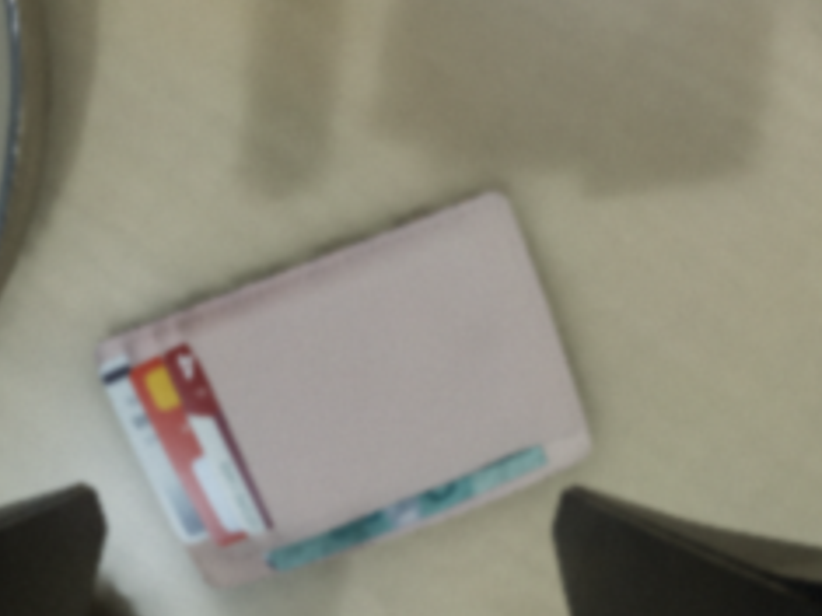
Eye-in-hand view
| the pink card wallet camera distance | 0.198 m |
| the pink card wallet end-to-end length | 0.112 m |
